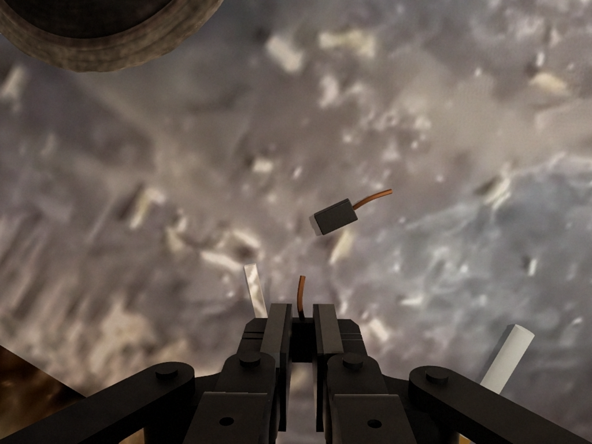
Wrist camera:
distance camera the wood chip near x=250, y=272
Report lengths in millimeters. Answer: 181 millimeters
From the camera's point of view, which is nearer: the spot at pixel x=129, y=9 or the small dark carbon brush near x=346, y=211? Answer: the spot at pixel x=129, y=9
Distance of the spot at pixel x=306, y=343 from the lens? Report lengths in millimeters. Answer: 157 millimeters
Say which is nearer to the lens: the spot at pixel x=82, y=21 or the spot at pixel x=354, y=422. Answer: the spot at pixel x=354, y=422
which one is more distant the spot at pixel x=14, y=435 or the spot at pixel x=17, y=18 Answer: the spot at pixel x=17, y=18
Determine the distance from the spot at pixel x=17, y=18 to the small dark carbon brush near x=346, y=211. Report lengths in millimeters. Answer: 121 millimeters
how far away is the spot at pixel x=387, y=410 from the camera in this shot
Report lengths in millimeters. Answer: 86 millimeters
